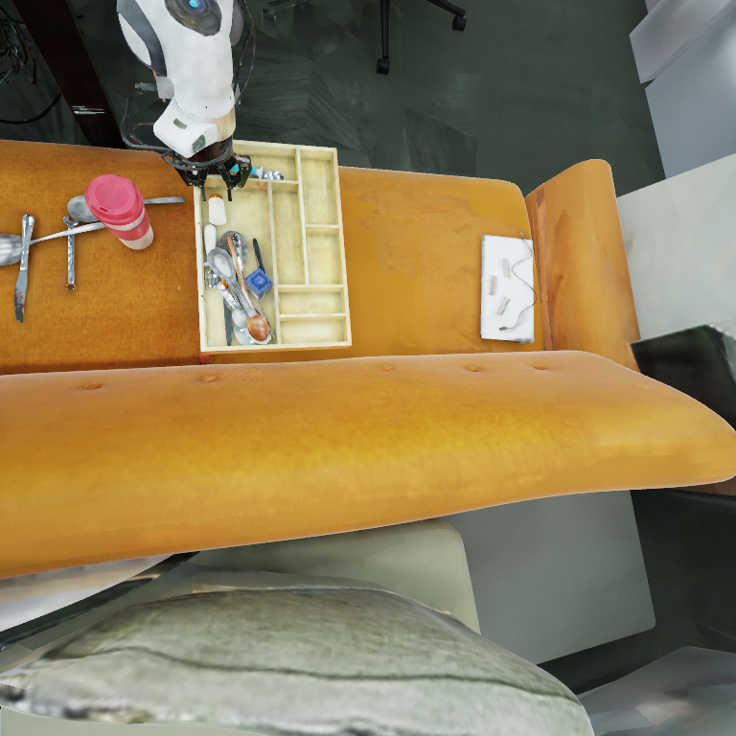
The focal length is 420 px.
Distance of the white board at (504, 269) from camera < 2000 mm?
yep
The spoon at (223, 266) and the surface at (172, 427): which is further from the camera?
the spoon at (223, 266)
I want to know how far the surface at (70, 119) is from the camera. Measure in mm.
approx. 1379 mm
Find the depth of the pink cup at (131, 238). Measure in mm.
approx. 872 mm
